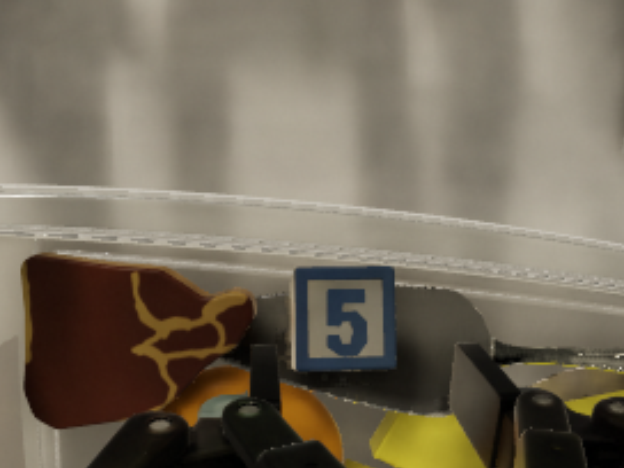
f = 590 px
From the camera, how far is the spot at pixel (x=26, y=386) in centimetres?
Roughly 18.5cm
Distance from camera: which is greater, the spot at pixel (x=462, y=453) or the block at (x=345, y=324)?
The spot at pixel (x=462, y=453)
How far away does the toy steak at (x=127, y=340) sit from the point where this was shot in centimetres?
Roughly 18.1cm
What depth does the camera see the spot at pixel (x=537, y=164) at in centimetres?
Roughly 20.6cm
